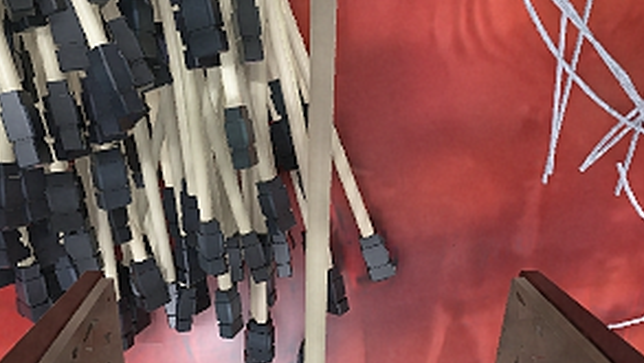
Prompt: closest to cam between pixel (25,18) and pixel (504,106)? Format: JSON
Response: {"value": "pixel (25,18)"}

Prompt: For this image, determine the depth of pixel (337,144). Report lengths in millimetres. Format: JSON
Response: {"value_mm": 199}

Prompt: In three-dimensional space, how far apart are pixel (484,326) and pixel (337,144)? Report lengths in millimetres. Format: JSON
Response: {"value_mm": 118}

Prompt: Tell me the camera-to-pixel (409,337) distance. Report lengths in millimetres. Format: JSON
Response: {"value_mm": 239}

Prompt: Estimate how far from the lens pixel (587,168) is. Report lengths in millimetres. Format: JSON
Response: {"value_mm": 223}

